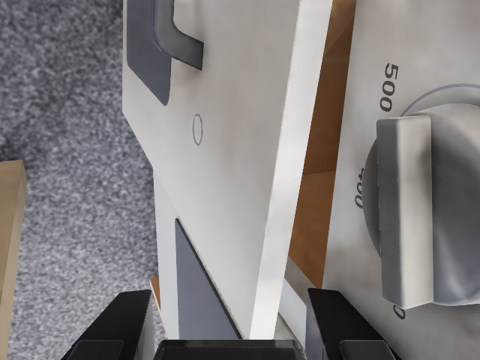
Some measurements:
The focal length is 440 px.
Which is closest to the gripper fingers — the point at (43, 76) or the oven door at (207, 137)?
The oven door at (207, 137).
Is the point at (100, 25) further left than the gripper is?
Yes.
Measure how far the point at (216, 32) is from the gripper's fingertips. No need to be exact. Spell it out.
Eleven centimetres.
